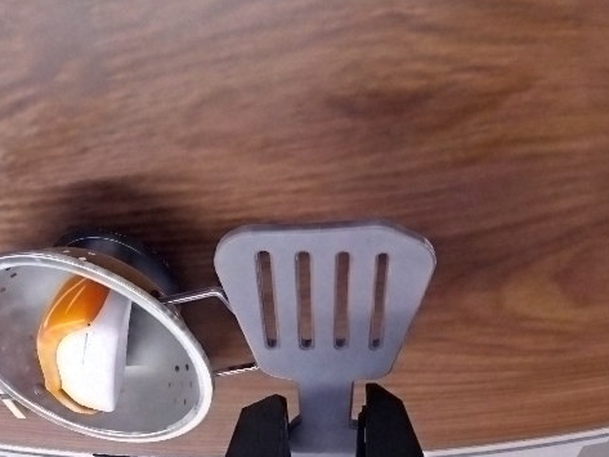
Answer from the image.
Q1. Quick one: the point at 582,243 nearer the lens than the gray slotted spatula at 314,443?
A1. No

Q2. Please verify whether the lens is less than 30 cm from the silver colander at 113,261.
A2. Yes

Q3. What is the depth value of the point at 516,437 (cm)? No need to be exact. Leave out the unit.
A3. 23

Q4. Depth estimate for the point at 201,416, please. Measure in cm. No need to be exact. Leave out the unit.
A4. 16

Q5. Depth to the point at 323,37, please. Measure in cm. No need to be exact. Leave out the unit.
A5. 13

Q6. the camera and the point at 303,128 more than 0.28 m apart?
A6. No

